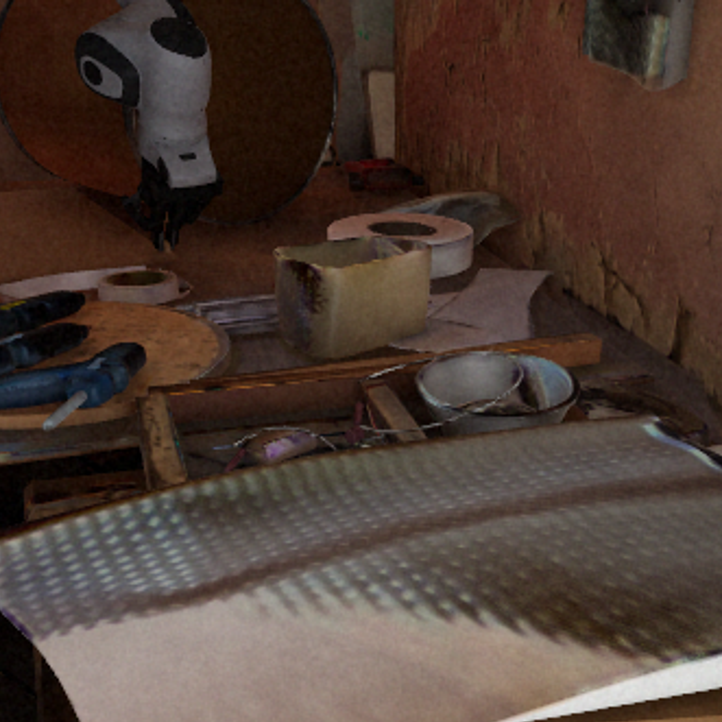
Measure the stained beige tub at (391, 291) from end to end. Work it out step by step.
Actual size: about 17.8 cm
Edges: (277, 306), (429, 287)
Apparent size = sqrt((429 - 277)^2 + (306 - 287)^2) = 153 px
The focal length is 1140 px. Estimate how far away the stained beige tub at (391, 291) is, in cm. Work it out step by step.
Distance from the camera = focal length * actual size / apparent size = 1140 * 17.8 / 153 = 132.6 cm
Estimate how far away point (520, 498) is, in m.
0.806
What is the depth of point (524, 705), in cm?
58.3
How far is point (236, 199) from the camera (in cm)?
184.3
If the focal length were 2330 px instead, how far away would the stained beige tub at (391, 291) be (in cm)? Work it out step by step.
Distance from the camera = focal length * actual size / apparent size = 2330 * 17.8 / 153 = 271.1 cm
